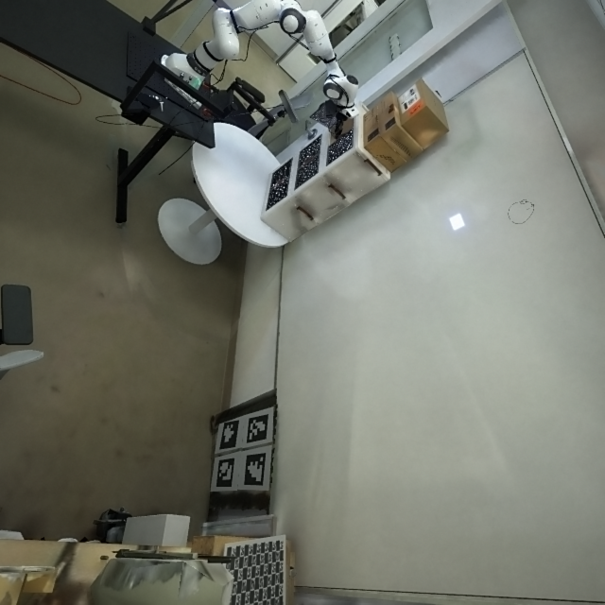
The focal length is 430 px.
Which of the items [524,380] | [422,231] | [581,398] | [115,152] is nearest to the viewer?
[581,398]

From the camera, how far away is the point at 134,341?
267.6 cm

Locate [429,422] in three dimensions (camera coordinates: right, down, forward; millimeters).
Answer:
(535, 503, 1815)

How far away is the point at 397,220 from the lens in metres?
2.424

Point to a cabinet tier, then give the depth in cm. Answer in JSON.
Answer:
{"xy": [308, 161], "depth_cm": 268.5}

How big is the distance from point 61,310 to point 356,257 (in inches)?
67.11

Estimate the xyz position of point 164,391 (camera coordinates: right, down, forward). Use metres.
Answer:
(-0.862, 0.560, 2.704)

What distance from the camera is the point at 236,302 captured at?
3369 mm

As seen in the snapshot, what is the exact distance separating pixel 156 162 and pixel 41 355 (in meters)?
2.475

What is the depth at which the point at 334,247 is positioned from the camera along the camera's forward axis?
8.995 ft

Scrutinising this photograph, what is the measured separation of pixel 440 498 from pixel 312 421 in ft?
2.630

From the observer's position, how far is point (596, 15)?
2.012 metres

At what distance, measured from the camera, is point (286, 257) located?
3085 millimetres

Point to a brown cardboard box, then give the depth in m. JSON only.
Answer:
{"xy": [423, 124], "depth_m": 2.287}

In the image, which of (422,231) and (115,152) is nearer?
(422,231)

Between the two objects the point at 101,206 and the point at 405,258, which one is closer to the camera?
the point at 405,258

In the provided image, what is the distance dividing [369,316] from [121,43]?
1.823 meters

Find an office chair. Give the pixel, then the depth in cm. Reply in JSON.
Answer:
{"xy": [12, 302], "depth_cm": 161.2}

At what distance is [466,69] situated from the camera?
2502mm

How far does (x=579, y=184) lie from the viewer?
1749 mm
